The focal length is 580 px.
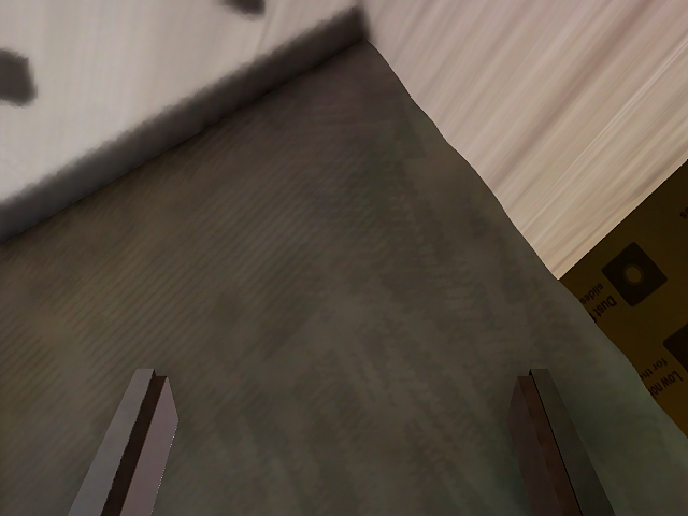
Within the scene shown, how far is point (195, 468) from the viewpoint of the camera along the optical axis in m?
0.161

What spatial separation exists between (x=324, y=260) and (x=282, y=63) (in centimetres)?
7.6

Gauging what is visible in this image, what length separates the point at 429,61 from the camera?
24.3cm

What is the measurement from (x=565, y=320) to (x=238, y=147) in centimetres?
12.2

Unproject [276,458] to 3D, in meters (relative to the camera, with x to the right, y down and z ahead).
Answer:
(-0.018, 0.054, 0.157)

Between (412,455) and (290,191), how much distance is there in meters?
0.091

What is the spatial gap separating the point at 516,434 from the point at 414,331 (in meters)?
0.047

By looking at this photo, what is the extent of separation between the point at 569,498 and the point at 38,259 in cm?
18.1

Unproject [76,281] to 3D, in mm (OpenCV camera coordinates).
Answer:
(-89, 8, 194)

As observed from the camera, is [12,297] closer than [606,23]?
Yes

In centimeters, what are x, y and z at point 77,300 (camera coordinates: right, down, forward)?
(-8.7, 1.4, 19.1)

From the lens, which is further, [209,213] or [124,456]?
[209,213]

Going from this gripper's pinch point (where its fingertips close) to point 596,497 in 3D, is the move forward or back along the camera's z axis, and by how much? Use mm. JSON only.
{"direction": "back", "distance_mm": 28}

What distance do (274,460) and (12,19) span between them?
13.5 centimetres

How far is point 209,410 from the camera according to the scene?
0.167m

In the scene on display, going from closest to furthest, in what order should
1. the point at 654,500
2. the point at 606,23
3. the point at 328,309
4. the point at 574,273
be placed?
the point at 654,500 < the point at 328,309 < the point at 606,23 < the point at 574,273

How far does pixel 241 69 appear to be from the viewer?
199 millimetres

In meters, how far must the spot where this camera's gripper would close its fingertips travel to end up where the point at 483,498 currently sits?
0.048

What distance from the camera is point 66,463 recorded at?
0.553 ft

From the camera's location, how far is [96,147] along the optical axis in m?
0.196

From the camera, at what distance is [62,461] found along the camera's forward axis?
0.169m

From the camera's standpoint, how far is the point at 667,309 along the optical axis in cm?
68.1

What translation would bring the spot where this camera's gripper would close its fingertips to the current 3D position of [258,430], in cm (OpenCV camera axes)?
(-2.3, 1.7, 3.4)

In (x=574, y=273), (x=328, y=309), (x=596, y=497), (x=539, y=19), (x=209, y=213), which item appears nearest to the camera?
(x=596, y=497)

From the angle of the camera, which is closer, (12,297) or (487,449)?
(487,449)

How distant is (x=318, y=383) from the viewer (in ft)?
0.538

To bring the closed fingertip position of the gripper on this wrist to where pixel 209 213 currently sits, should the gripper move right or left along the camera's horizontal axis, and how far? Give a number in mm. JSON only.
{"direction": "left", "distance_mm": 45}
